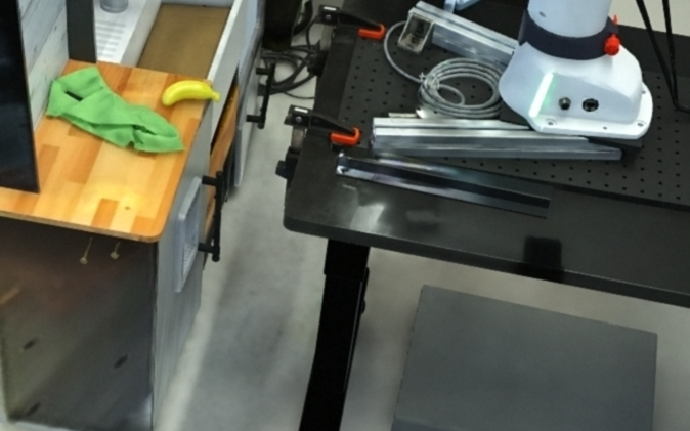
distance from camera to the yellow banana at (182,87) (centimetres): 249
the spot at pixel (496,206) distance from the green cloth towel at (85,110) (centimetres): 71
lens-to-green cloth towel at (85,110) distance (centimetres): 243
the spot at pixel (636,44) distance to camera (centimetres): 247
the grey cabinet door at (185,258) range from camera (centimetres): 260
